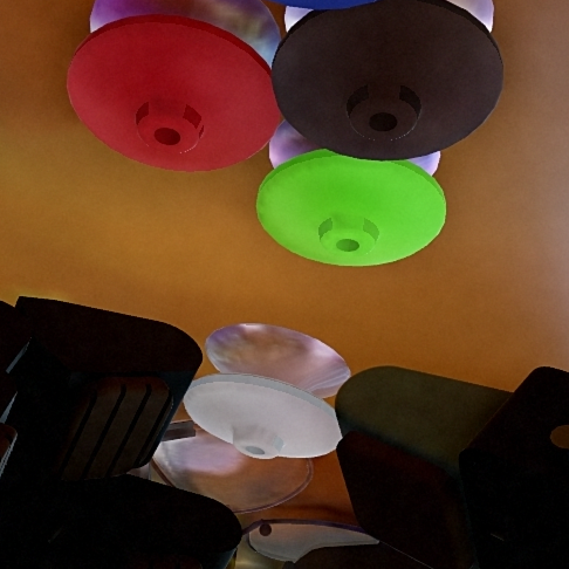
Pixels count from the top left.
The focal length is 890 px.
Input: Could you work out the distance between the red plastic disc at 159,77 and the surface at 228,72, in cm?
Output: Around 0.7 centimeters, point to point.
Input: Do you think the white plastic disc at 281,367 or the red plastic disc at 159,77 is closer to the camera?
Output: It looks like the red plastic disc is nearer.
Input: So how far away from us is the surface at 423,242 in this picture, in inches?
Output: The surface at 423,242 sits about 4.7 inches away.
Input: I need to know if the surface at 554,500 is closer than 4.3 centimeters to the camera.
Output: No
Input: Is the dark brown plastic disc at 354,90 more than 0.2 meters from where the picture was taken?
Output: No
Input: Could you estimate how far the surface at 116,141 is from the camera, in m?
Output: Around 0.105 meters.
